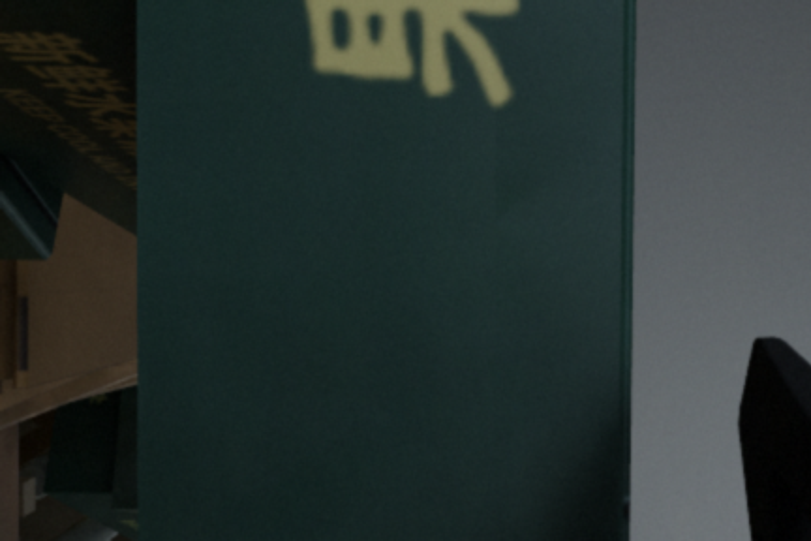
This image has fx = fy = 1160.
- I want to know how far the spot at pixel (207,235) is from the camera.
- I'd estimate 15.4 cm.
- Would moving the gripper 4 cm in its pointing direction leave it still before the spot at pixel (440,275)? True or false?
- false
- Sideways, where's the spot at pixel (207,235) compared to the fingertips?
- 2.2 cm to the left to line up with the spot at pixel (207,235).
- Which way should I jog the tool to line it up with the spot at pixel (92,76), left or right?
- left
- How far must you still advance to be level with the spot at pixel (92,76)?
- Approx. 8.6 cm.
